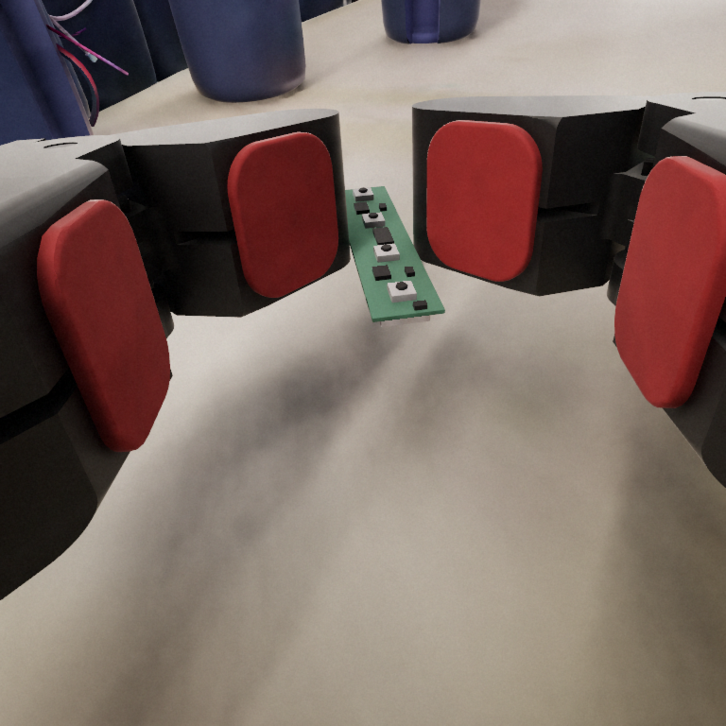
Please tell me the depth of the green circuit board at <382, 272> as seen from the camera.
The depth is 129mm.

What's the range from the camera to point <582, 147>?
Roughly 103mm.

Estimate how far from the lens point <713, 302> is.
I'd say 65mm.

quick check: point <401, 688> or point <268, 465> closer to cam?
Point <401, 688> is nearer.

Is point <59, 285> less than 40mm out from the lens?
no

